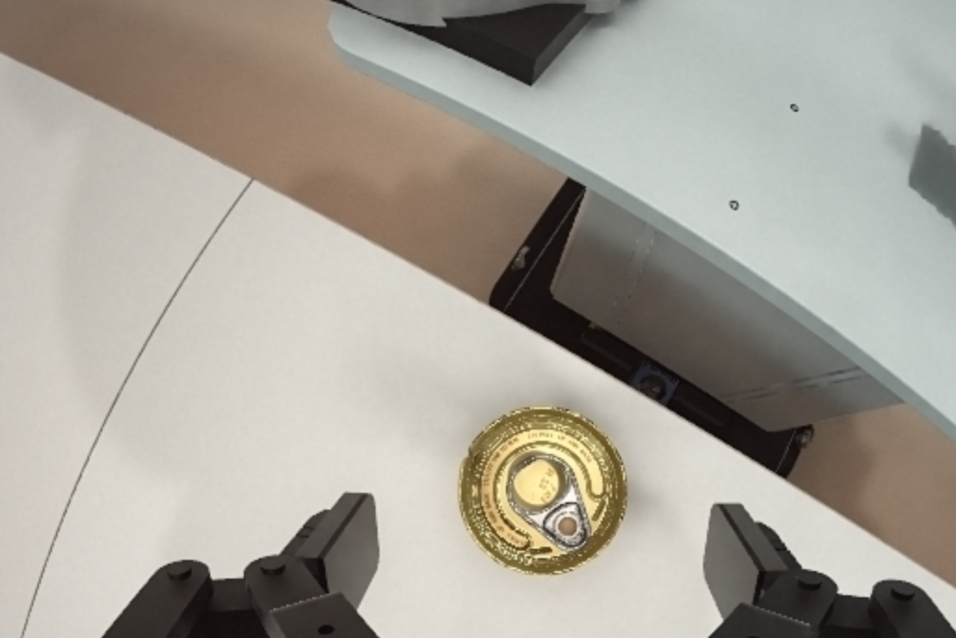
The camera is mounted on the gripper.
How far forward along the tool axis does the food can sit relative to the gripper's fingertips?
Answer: 1.0 inches
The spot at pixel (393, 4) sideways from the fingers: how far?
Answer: left by 2.7 inches
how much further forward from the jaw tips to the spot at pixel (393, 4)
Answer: 4.8 inches
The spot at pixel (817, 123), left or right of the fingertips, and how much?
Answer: right by 5.7 inches
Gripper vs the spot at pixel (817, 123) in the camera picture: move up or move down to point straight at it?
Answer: up
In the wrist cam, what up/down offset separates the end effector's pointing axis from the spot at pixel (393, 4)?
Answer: up by 7.5 inches
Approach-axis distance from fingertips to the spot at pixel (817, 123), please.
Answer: 6.2 inches
